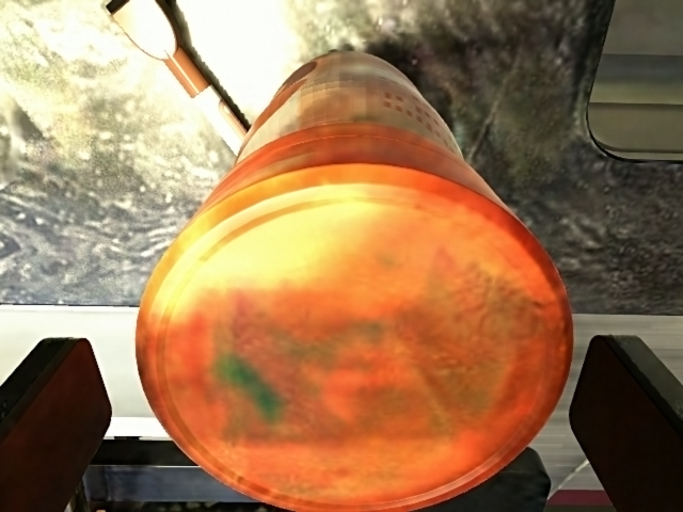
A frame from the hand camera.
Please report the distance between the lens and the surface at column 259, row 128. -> 13.3 centimetres
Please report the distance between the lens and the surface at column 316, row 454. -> 9.2 centimetres
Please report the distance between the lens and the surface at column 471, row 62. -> 22.1 centimetres
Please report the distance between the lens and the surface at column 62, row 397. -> 7.7 centimetres
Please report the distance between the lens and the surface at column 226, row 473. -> 9.3 centimetres
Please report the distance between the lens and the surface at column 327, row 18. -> 21.3 centimetres
